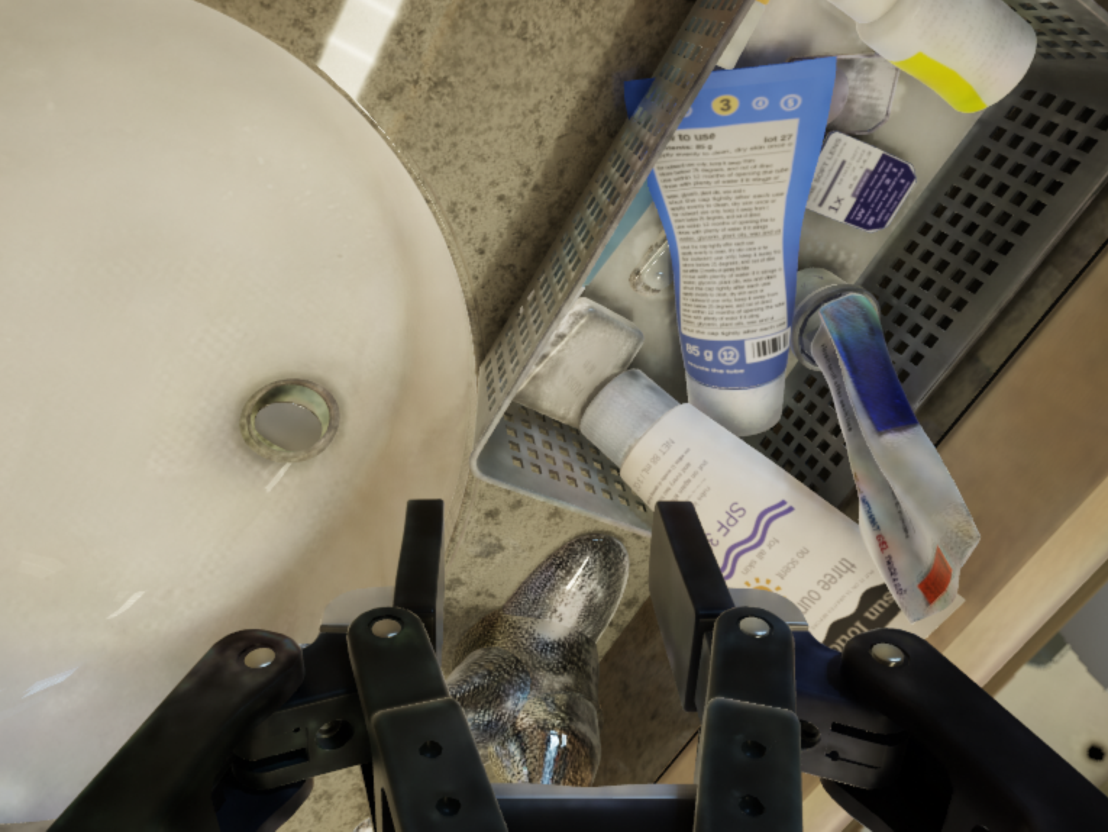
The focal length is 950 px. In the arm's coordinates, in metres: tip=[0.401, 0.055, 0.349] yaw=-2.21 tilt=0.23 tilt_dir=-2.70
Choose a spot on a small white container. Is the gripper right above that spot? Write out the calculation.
Small white container: at (943, 45)
Spot straight below the gripper: (385, 154)
Gap right in the picture ~ 0.166 m
Gap up in the picture ~ 0.062 m
Picture right, in the arm's axes = (cos(yaw), sin(yaw)) = (cos(-2.21), sin(-2.21)) = (-0.597, -0.803)
Picture up, in the arm's axes = (-sin(yaw), cos(yaw)) = (0.803, -0.597)
Move = gap right * picture right + gap up * picture up = 0.166 * (-0.597, -0.803) + 0.062 * (0.803, -0.597) = (-0.049, -0.170) m
New position = tip + move = (0.401, 0.055) + (-0.049, -0.170) = (0.352, -0.115) m
Length of the move = sqrt((-0.049)**2 + (-0.170)**2) = 0.177 m
Lined up (within 0.02 m)? 0.177 >= 0.02, so no
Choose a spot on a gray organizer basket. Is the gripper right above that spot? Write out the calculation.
Gray organizer basket: at (1078, 78)
Spot straight below the gripper: (385, 154)
Gap right in the picture ~ 0.239 m
Gap up in the picture ~ 0.044 m
Picture right, in the arm's axes = (cos(yaw), sin(yaw)) = (cos(-2.21), sin(-2.21)) = (-0.597, -0.803)
Picture up, in the arm's axes = (-sin(yaw), cos(yaw)) = (0.803, -0.597)
Move = gap right * picture right + gap up * picture up = 0.239 * (-0.597, -0.803) + 0.044 * (0.803, -0.597) = (-0.107, -0.218) m
New position = tip + move = (0.401, 0.055) + (-0.107, -0.218) = (0.294, -0.163) m
Length of the move = sqrt((-0.107)**2 + (-0.218)**2) = 0.243 m
Lined up (within 0.02 m)? 0.243 >= 0.02, so no
